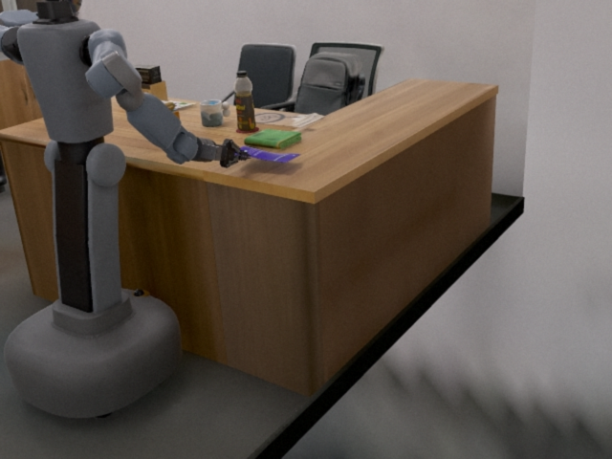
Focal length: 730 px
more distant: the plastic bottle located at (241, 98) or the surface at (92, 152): The plastic bottle located at (241, 98).
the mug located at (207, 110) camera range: 2.94 meters.
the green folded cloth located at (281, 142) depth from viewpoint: 2.63 meters.
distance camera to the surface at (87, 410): 2.42 meters.
